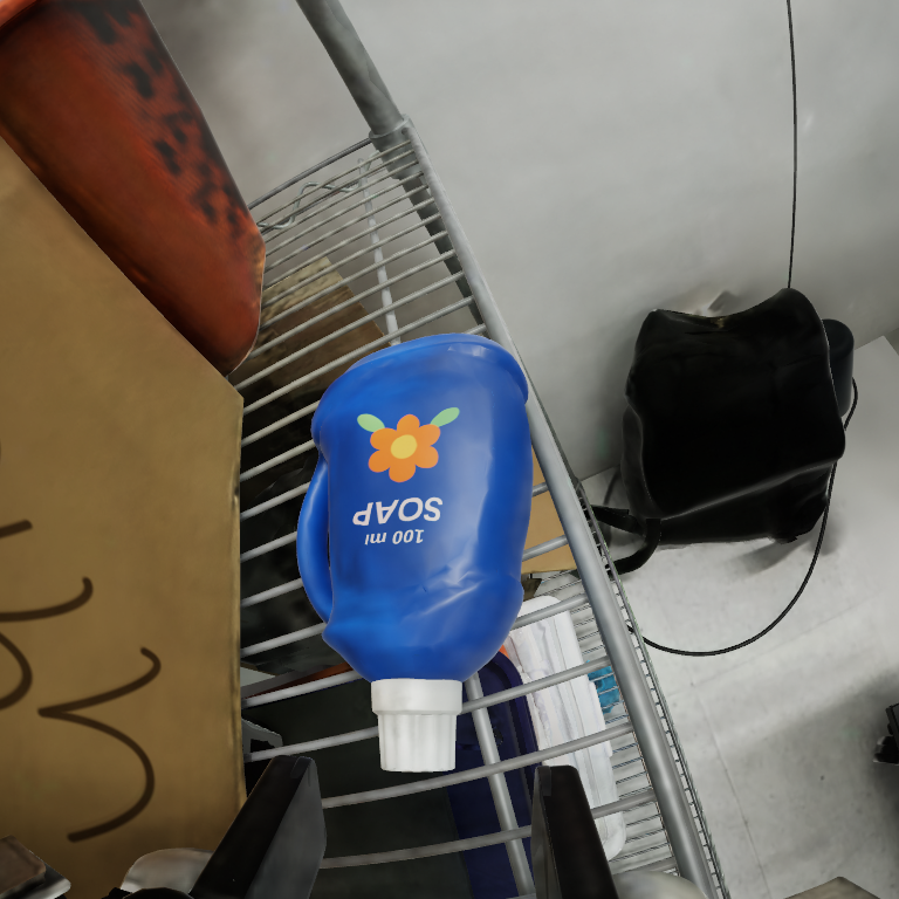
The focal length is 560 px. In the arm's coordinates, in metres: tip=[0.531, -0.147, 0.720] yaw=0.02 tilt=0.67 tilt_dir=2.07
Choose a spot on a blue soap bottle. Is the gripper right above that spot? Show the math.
Blue soap bottle: at (436, 541)
Spot straight below the gripper: (654, 760)
Error right in the image: about -0.008 m
Error up in the image: about 0.061 m
Image right, in the arm's axes = (cos(yaw), sin(yaw)) = (cos(0.02), sin(0.02)) = (1.000, 0.020)
Image up, in the arm's axes = (-sin(yaw), cos(yaw)) = (-0.020, 1.000)
Move = error right * image right + error up * image up = -0.008 * (1.000, 0.020) + 0.061 * (-0.020, 1.000) = (-0.009, 0.061) m
Target = tip + move = (0.531, -0.147) + (-0.009, 0.061) = (0.522, -0.086) m
Distance to move = sqrt((-0.009)^2 + 0.061^2) = 0.062 m
Lined up (within 0.02 m)? 0.062 >= 0.02, so no
